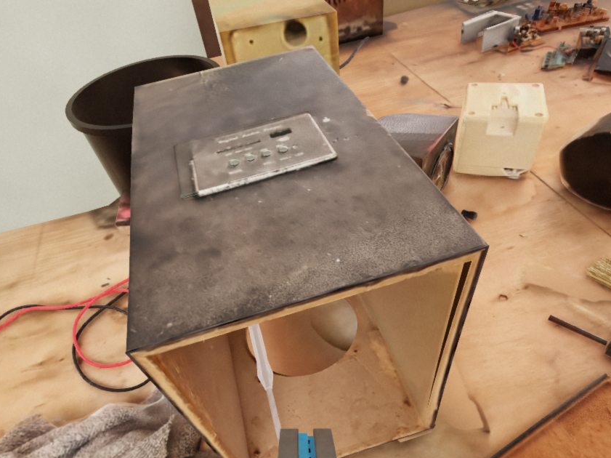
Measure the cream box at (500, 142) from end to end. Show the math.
Real size ≈ 12.4 cm
Edges: (500, 82), (500, 175)
Size in pixels = 175 − 82 = 93 px
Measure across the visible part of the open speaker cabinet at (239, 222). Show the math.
Real size ≈ 33.0 cm
Edges: (133, 102), (426, 433)
Size in pixels = √((426 − 133)² + (433 − 102)²) = 442 px
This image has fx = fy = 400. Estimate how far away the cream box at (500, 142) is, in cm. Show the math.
Depth = focal length × real size ÷ size in pixels = 400 × 12.4 ÷ 93 = 53.3 cm
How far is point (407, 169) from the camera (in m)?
0.204
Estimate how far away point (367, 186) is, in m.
0.200
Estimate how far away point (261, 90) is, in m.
0.290
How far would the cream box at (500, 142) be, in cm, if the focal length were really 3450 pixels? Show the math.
Depth = focal length × real size ÷ size in pixels = 3450 × 12.4 ÷ 93 = 460.0 cm
